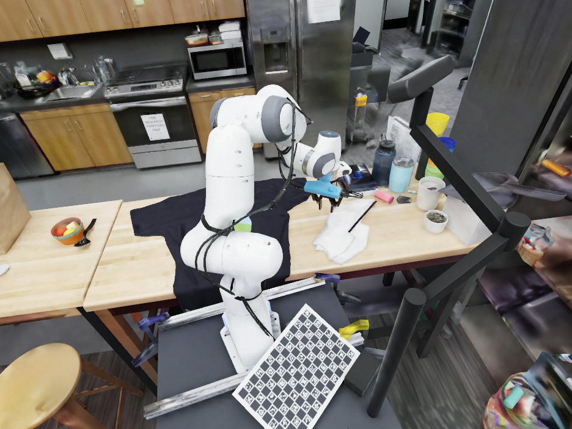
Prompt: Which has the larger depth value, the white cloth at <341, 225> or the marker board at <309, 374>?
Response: white cloth

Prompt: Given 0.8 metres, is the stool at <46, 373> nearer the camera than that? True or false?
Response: false

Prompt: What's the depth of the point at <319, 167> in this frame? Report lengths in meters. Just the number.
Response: 1.05

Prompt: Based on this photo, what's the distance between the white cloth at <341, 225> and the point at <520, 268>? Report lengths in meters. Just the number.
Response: 1.25

